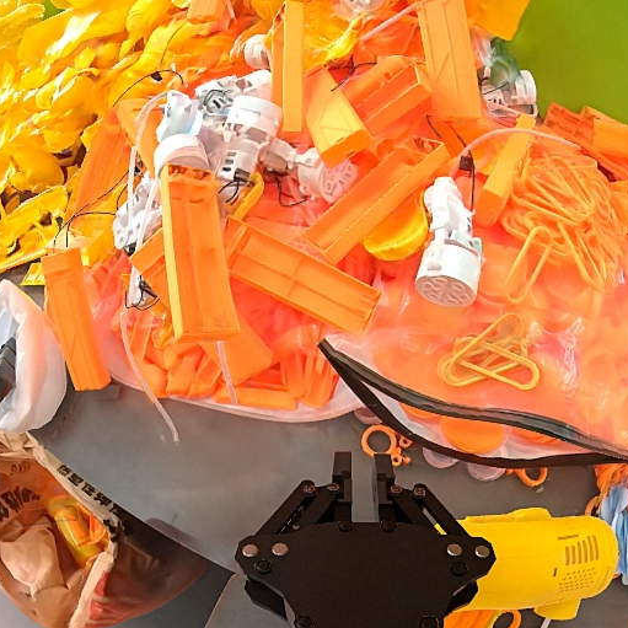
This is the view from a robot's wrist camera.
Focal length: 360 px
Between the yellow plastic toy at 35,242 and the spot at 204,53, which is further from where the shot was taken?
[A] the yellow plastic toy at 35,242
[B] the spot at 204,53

[A] the yellow plastic toy at 35,242

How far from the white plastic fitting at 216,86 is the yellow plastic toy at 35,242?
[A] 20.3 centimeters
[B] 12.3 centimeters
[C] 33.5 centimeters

[C] 33.5 centimeters

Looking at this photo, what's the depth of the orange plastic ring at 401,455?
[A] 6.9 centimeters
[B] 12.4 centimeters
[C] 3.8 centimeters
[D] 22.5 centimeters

[D] 22.5 centimeters

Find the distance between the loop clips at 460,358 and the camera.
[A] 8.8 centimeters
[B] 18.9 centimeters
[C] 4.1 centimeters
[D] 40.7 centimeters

[B] 18.9 centimeters

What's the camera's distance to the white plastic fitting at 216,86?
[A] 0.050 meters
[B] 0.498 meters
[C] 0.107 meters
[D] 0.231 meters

[D] 0.231 meters

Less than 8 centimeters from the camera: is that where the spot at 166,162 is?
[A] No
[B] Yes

[A] No

